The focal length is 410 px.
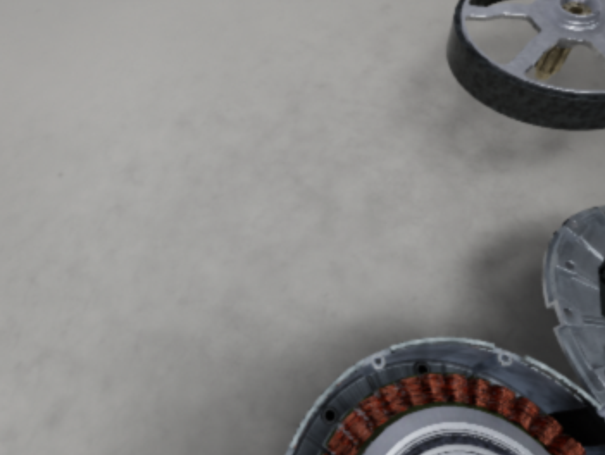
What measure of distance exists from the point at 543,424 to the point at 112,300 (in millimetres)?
178

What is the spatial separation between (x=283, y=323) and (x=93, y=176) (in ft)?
0.47

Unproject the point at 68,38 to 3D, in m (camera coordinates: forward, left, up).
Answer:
(0.299, 0.174, 0.139)

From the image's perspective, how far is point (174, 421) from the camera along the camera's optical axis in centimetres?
16.8

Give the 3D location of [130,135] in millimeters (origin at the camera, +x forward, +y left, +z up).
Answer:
(247, 105, 56)

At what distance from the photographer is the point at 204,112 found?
250 mm

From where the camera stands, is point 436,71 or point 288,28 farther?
point 288,28

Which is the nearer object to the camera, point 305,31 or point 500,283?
point 500,283

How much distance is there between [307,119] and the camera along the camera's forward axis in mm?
239

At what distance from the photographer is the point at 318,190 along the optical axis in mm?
215

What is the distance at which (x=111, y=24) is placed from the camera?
0.989 feet

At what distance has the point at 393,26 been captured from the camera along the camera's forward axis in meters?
0.27

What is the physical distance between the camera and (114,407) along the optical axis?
17.3 cm

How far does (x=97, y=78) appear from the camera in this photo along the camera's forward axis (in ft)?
0.90

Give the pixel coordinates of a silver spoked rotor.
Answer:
[595, 11]

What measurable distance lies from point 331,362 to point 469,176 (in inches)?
4.54

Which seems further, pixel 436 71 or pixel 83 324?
pixel 436 71

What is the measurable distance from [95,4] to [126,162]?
16.9 centimetres
